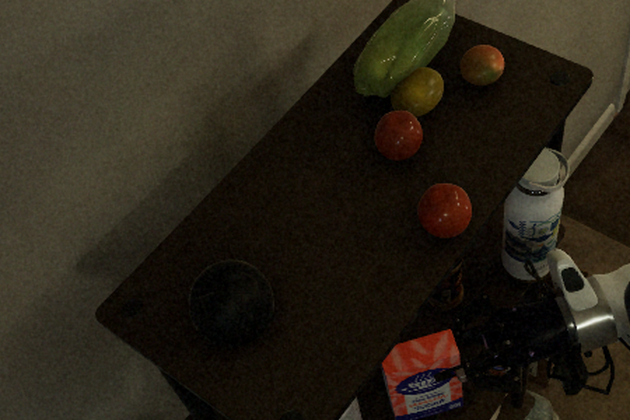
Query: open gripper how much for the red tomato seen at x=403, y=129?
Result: 5.4 cm wide.
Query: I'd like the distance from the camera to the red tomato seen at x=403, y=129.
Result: About 96.1 cm.
